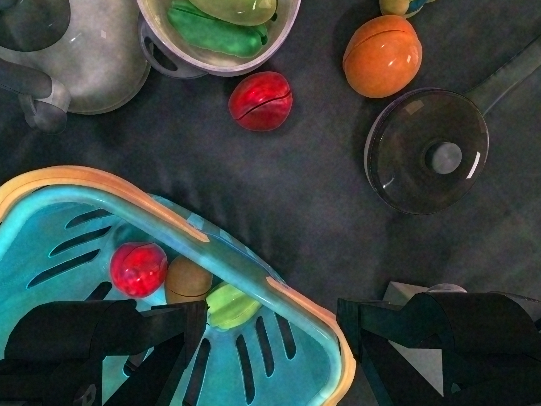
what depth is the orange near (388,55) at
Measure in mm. 206 millimetres
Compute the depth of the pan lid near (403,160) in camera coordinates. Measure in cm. 24.5 centimetres
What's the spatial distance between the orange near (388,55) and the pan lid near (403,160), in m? 0.088 metres
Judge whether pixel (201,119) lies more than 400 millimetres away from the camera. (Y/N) N
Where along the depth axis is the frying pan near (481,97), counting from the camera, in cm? 25.2 centimetres
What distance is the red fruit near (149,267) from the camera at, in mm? 252 millimetres
